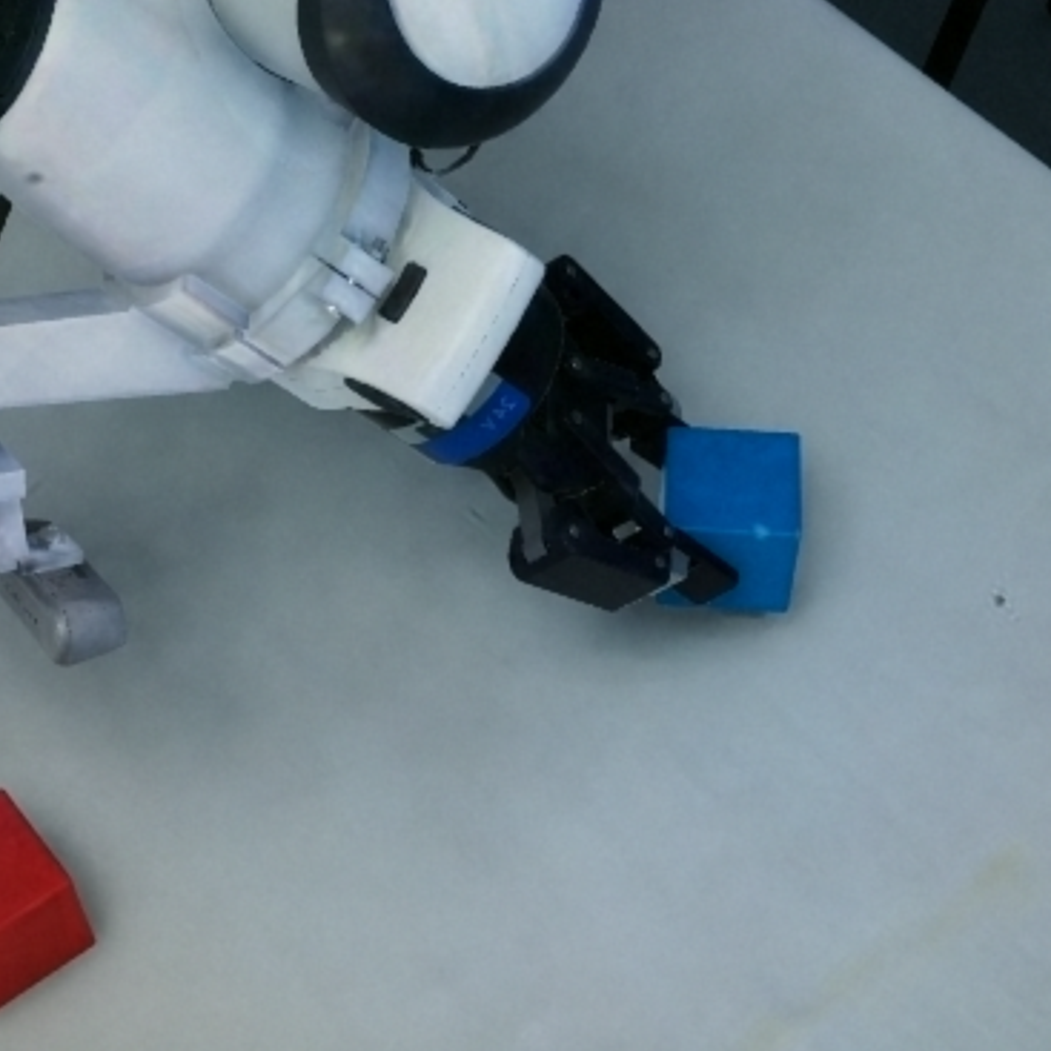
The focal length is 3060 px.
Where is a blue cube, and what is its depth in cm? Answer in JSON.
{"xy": [737, 485], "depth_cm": 113.7}
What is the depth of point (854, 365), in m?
1.24
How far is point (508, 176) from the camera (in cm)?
131.9
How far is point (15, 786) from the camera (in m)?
1.17
